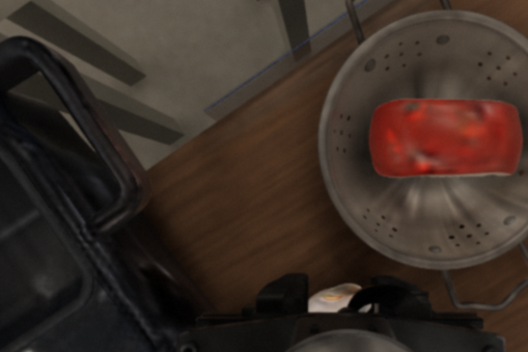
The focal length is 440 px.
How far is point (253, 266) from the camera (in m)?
0.210
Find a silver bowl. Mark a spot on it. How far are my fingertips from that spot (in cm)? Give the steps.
Where the fingertips would meet: pixel (337, 297), depth ≈ 19.9 cm
Silver bowl: pixel (463, 47), depth ≈ 17.6 cm
Ahead = object depth − fingertip depth = 17.6 − 19.9 = -2.3 cm
Right of the fingertips ≈ 4.9 cm
Down from the fingertips ≈ -10.3 cm
Total distance = √(ahead² + right² + down²) = √((-2.3)² + 4.9² + (-10.3)²) = 11.6 cm
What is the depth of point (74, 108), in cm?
15.8
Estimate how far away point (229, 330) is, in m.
0.134
